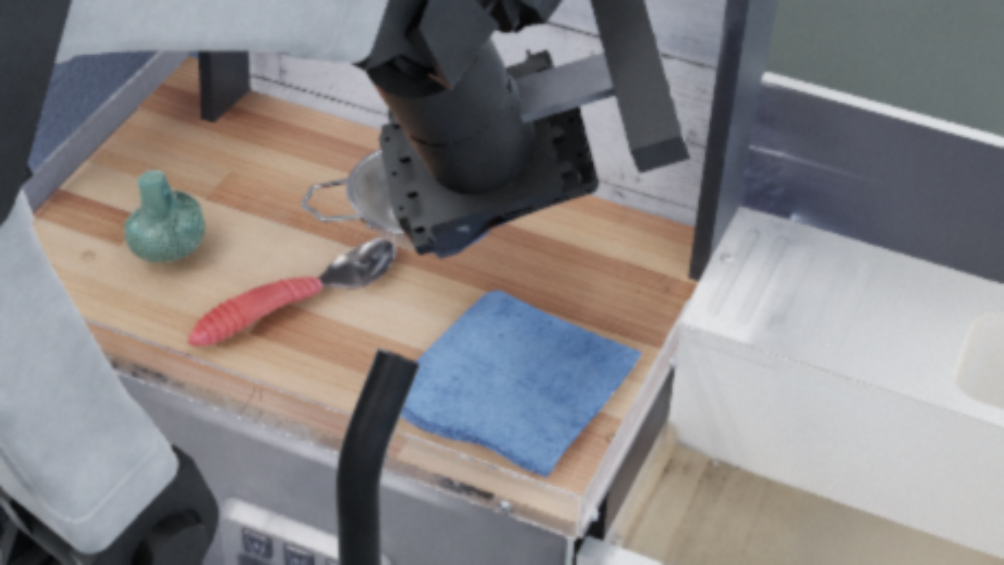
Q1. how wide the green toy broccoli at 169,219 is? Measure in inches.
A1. 1.7 inches

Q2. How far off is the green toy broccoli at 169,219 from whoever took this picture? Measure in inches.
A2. 42.0 inches

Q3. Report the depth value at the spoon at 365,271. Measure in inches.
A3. 42.7 inches

